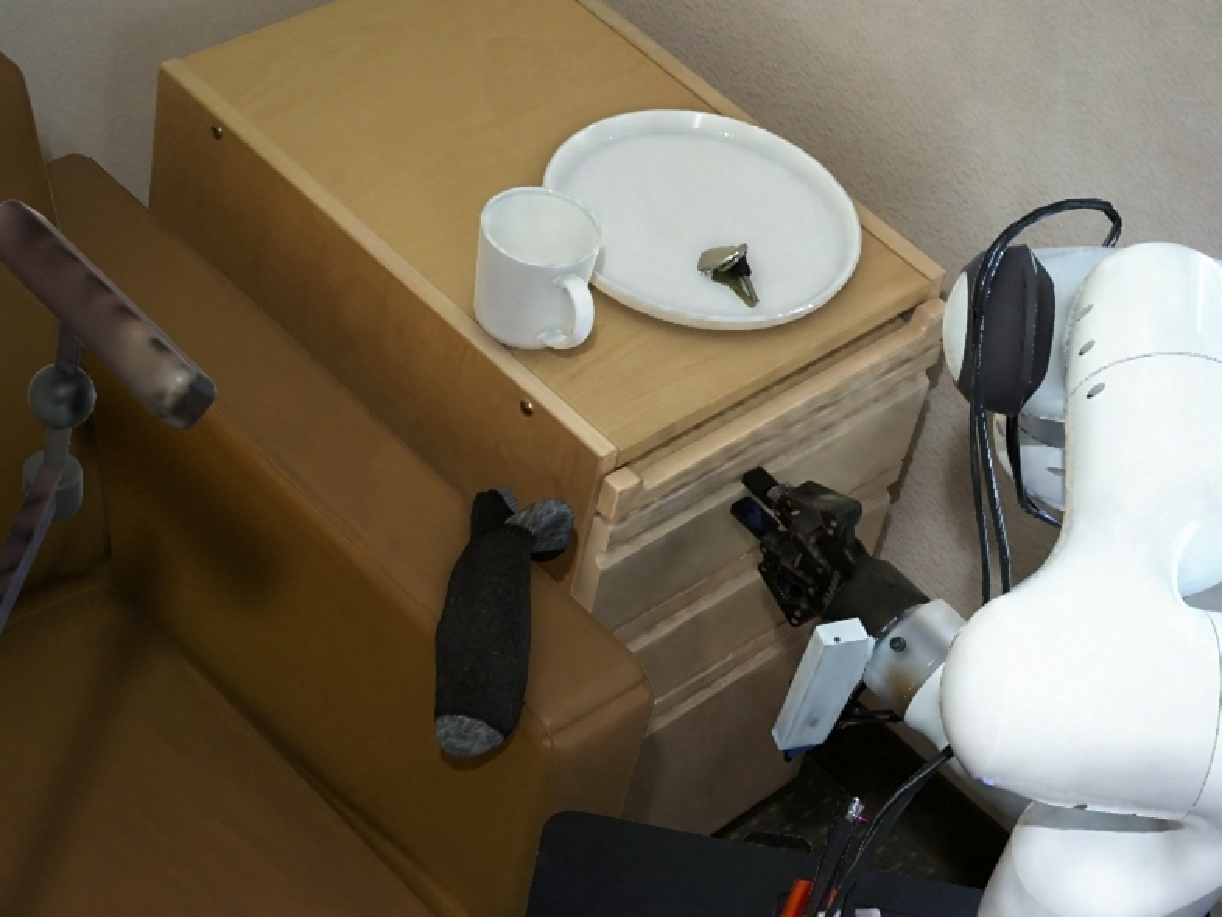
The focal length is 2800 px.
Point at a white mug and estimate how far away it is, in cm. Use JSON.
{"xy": [548, 256], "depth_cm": 217.8}
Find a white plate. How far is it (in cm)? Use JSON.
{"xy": [738, 186], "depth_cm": 234.2}
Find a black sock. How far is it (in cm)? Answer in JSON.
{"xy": [472, 653], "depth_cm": 195.7}
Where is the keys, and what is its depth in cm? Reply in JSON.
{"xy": [729, 273], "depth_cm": 225.2}
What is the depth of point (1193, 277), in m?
1.567
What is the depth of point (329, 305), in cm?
226.9
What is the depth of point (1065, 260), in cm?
166.8
